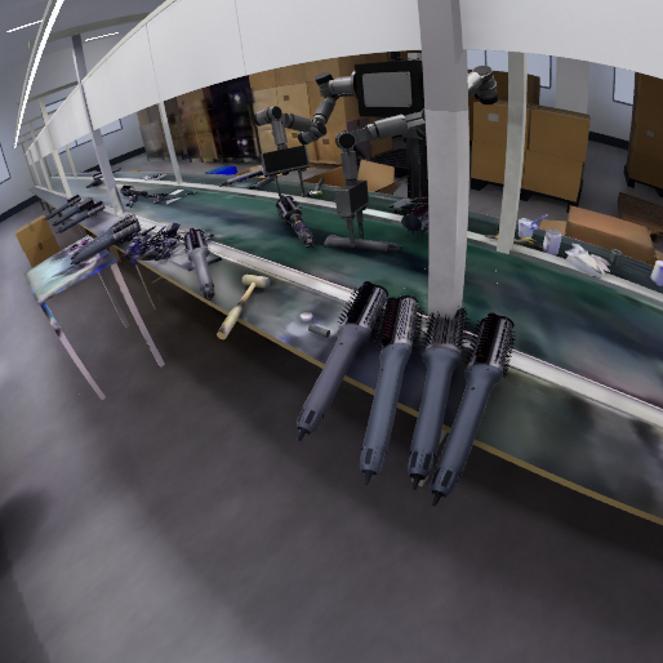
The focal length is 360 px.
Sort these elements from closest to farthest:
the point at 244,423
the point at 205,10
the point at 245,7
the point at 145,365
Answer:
the point at 245,7
the point at 205,10
the point at 244,423
the point at 145,365

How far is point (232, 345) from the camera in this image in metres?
1.895

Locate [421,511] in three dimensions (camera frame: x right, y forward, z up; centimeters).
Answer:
(30.8, 110.3, -62.7)

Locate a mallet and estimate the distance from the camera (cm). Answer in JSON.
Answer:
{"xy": [222, 334], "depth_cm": 80.3}

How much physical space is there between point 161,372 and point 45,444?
2.653 ft

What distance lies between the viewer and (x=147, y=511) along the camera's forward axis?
1.162 m

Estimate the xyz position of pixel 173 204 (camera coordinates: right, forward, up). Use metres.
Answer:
(-0.893, 1.777, 0.704)

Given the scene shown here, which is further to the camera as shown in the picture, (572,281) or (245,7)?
(572,281)

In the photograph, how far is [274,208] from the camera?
4.815ft

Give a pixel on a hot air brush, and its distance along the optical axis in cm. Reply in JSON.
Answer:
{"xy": [441, 345], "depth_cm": 63.0}

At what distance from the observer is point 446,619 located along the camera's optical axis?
0.795m

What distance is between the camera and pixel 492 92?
0.952 m

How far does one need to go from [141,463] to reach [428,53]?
1679 mm

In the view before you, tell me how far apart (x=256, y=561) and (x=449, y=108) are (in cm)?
132.1

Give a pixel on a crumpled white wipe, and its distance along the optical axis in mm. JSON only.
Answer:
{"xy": [590, 266], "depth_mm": 826}

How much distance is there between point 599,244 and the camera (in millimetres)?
1455

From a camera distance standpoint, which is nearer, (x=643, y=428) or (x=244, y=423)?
(x=643, y=428)

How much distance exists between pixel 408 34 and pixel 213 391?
5.260 feet

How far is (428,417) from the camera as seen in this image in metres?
0.531

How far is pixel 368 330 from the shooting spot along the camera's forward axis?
2.314ft
